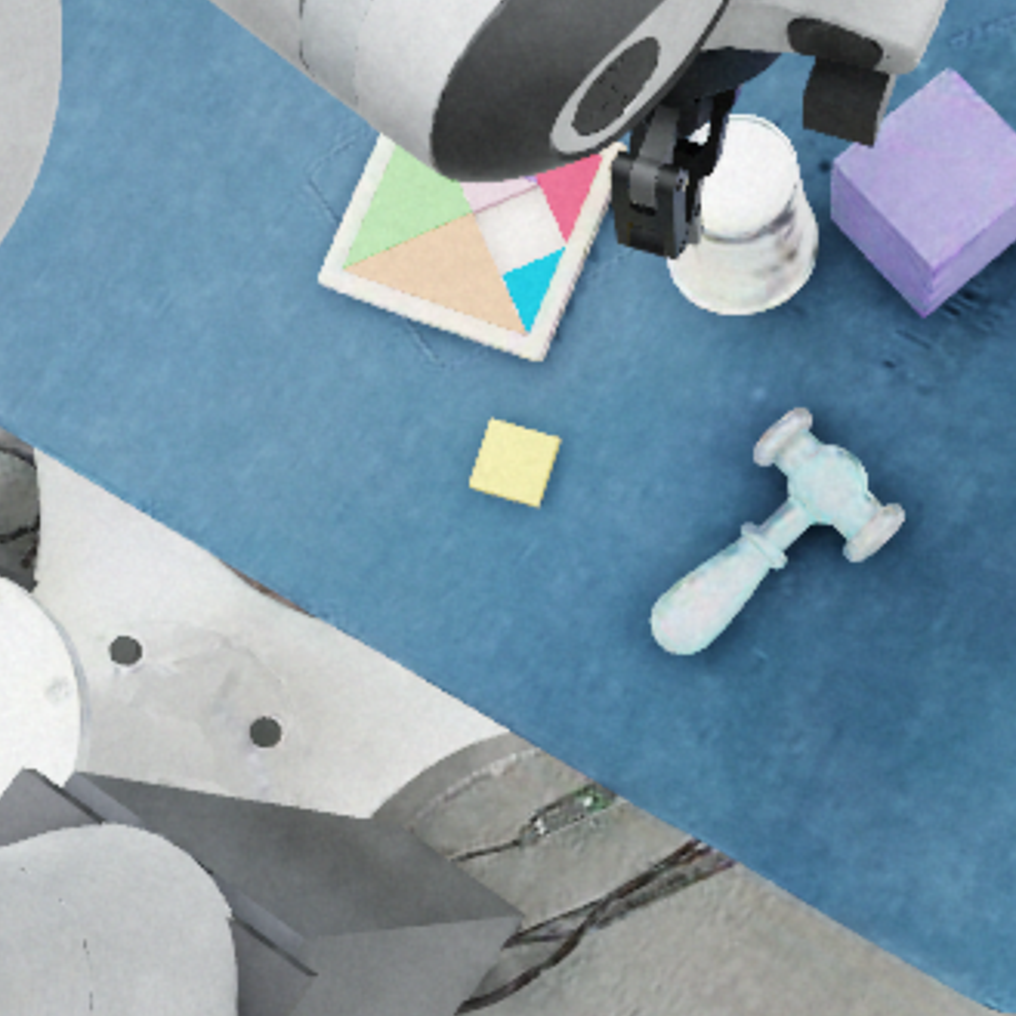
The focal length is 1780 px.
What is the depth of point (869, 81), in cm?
57.4
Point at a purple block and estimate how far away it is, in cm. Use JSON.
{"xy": [943, 180], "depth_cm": 81.9}
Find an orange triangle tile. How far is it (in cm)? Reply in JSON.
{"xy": [427, 267], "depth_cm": 88.4}
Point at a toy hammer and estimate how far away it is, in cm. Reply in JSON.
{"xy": [687, 603], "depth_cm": 82.4}
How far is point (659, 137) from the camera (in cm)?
63.8
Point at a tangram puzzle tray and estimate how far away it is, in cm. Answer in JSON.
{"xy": [520, 236], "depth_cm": 89.2}
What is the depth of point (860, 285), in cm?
88.3
